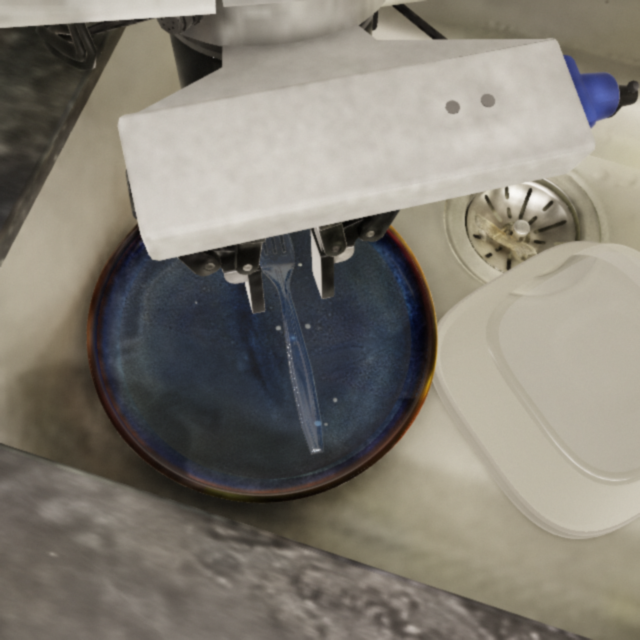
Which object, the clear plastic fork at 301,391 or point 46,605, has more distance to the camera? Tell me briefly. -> The clear plastic fork at 301,391 is deeper.
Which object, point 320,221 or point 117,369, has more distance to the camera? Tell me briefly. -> Point 117,369 is deeper.
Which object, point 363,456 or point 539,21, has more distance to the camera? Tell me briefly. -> Point 539,21 is deeper.
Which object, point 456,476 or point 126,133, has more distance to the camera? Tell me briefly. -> Point 456,476 is deeper.
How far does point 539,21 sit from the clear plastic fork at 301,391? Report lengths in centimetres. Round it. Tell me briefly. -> It's about 31 centimetres.
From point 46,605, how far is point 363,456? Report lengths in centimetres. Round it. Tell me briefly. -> 20 centimetres
